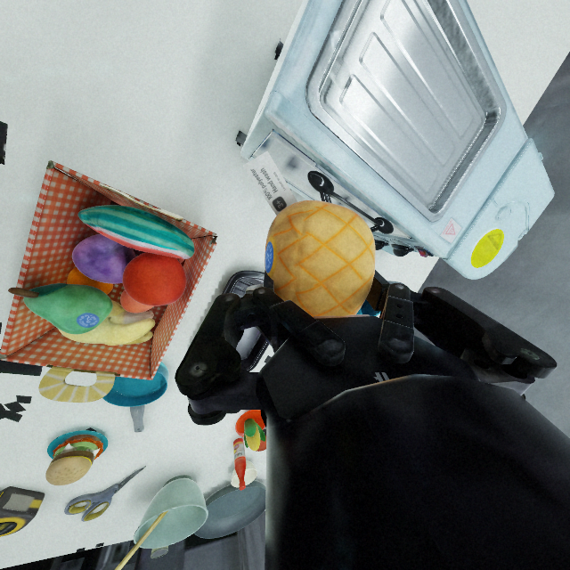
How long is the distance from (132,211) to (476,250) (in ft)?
1.625

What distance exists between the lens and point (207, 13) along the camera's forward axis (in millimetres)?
270

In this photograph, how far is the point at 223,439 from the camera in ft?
1.904

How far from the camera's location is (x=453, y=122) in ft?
0.751

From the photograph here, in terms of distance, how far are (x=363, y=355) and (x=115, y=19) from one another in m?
0.466

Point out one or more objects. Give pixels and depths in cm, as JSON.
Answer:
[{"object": "red plush fruit", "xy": [163, 274], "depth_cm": 26.8}, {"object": "light green bowl", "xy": [177, 520], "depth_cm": 56.5}, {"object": "plush pineapple", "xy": [328, 258], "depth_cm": 11.6}, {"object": "light blue toaster oven", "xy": [480, 225], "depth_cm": 29.1}, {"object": "plush watermelon slice", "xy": [136, 230], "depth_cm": 24.2}, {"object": "ridged silver metal panel", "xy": [421, 138], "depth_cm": 22.4}]

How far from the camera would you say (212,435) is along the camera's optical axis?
55.9 centimetres

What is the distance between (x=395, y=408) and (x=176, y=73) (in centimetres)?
44.1

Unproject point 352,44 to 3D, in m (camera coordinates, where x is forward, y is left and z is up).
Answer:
(0.171, -0.058, 0.208)

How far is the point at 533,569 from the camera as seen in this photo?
2.1cm

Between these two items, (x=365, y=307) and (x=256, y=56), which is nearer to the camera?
(x=256, y=56)

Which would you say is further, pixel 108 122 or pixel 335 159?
pixel 108 122

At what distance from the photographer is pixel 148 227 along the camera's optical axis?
249 millimetres

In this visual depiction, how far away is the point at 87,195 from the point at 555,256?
1.104 meters

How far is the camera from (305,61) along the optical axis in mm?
158

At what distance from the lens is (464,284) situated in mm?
753

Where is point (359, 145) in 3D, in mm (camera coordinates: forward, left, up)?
(194, -73, 137)
